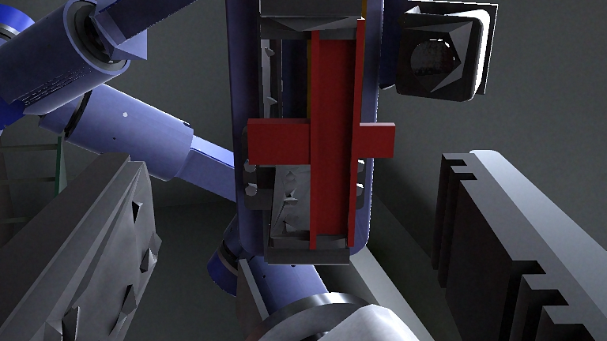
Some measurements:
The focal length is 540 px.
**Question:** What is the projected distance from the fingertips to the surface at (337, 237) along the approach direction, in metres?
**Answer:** 0.025 m

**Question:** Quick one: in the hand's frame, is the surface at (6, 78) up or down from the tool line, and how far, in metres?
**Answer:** 0.072 m down

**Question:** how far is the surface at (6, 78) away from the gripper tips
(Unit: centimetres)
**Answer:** 42.7 cm

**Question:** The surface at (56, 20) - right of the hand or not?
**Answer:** no

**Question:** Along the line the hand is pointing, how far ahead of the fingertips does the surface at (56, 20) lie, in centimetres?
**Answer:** 34.5 cm

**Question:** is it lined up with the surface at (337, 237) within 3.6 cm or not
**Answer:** yes

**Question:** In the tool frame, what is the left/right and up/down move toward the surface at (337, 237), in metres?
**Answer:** 0.007 m right, then 0.020 m down

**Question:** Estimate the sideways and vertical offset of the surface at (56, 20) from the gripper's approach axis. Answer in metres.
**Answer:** 0.177 m left, then 0.026 m down

